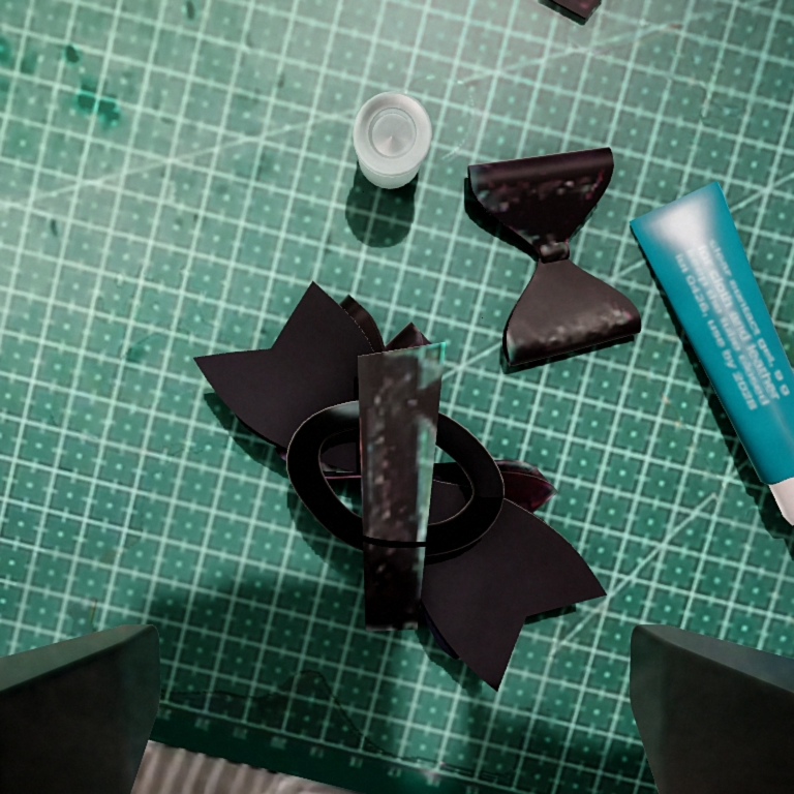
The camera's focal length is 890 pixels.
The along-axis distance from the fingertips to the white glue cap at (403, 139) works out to 3.3 inches.
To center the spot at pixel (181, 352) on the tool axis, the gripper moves 2.1 inches left and 1.4 inches up.
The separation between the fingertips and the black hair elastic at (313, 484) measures 3.2 inches.
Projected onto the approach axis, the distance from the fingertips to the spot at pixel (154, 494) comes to 4.3 inches.
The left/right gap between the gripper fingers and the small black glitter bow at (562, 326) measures 1.6 inches right.
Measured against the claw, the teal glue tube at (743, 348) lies right.
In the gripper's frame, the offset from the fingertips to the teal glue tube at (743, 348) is 3.2 inches right, 1.4 inches up and 4.0 inches forward.
